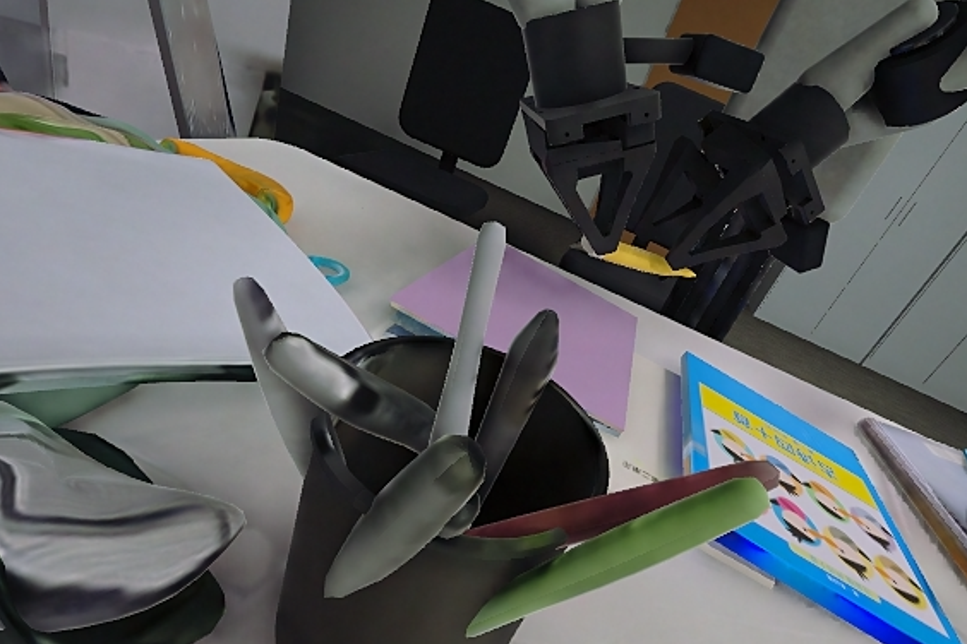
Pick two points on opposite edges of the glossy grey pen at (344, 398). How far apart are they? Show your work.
Actual size ≈ 1.2 cm
Endpoints: (335, 416), (361, 368)
Size in pixels = √((361 − 335)² + (416 − 368)²) = 55 px
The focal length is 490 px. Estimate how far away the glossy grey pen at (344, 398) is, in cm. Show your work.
Distance = focal length × actual size / size in pixels = 490 × 1.2 / 55 = 10.7 cm
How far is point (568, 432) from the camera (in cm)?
16.5
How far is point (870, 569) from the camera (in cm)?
29.0
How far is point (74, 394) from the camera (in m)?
0.194
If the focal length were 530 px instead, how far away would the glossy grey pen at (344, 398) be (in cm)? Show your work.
Distance = focal length × actual size / size in pixels = 530 × 1.2 / 55 = 11.6 cm
